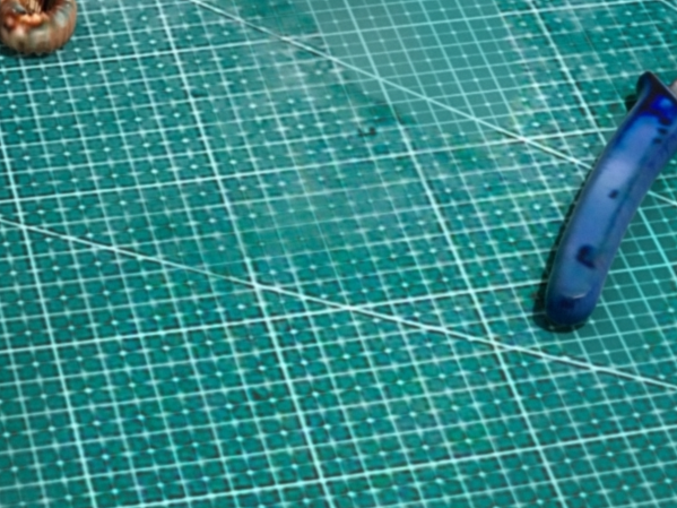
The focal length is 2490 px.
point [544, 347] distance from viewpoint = 57.7 cm
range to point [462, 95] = 64.0 cm
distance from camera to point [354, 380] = 56.5 cm
